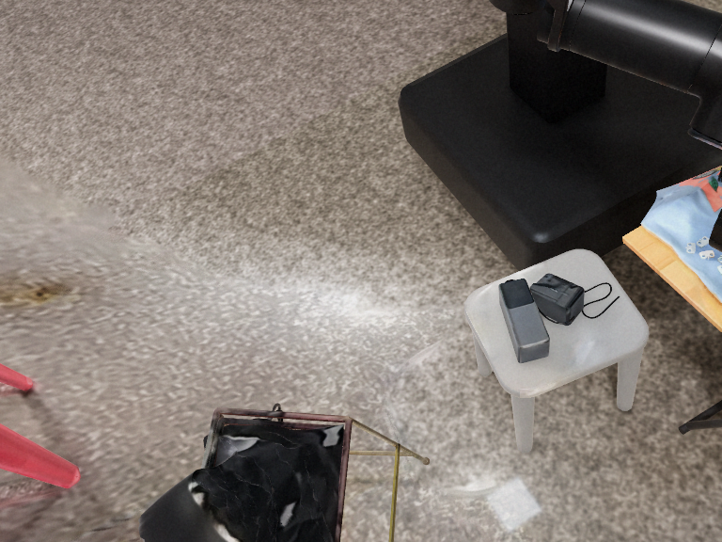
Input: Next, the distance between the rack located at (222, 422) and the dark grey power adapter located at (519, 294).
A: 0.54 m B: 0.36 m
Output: A
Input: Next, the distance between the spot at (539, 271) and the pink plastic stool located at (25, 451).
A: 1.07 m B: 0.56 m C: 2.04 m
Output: A
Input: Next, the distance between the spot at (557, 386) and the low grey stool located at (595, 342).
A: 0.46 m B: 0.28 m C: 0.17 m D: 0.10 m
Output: D
